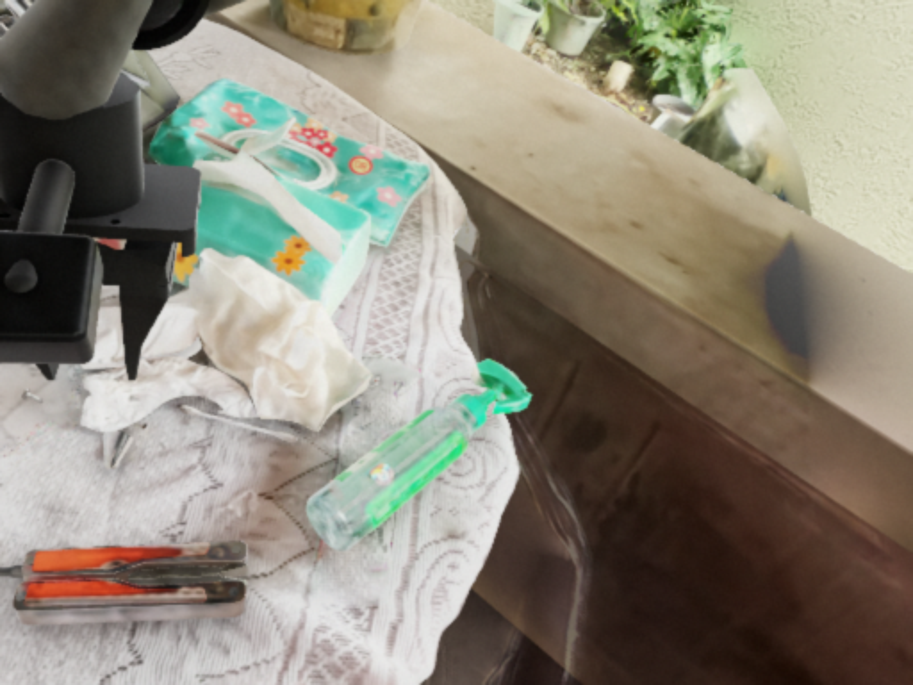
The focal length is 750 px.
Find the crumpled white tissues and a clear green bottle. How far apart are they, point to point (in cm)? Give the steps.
Crumpled white tissues: at (279, 343), depth ≈ 45.2 cm
Clear green bottle: at (425, 455), depth ≈ 43.5 cm
Offset across the image ≈ 11.0 cm
Depth offset = 45.2 - 43.5 = 1.7 cm
Straight-line distance = √(offset across the image² + depth offset²) = √(11.0² + 1.7²) = 11.1 cm
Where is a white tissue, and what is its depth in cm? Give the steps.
Location: (106, 407)
Edge pixels: (85, 398), (238, 383)
Size in pixels = √((238 - 85)² + (398 - 383)²) = 154 px
Actual size ≈ 9.0 cm
Depth = focal length × actual size / size in pixels = 750 × 9.0 / 154 = 43.8 cm
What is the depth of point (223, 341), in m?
0.473
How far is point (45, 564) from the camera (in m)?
0.362
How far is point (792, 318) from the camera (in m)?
0.713
